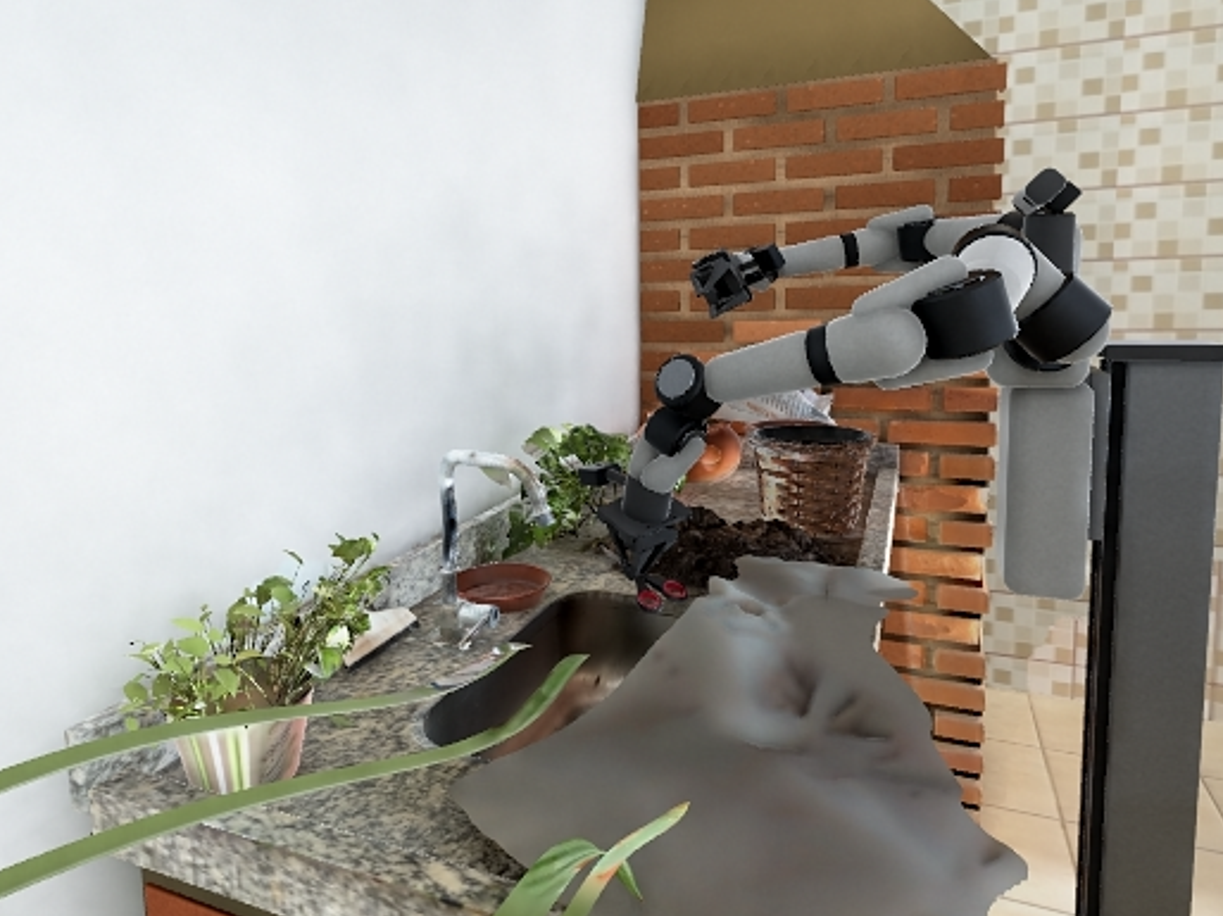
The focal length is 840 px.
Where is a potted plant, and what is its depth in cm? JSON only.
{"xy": [293, 688], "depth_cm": 72.4}
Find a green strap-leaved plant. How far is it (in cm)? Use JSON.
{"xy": [205, 810], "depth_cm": 34.5}
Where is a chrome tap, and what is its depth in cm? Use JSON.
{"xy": [446, 634], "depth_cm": 101.9}
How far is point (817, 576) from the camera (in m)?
1.028
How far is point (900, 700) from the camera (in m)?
0.749
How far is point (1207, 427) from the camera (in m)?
1.035
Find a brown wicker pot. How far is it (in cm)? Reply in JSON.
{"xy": [824, 474], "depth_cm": 136.3}
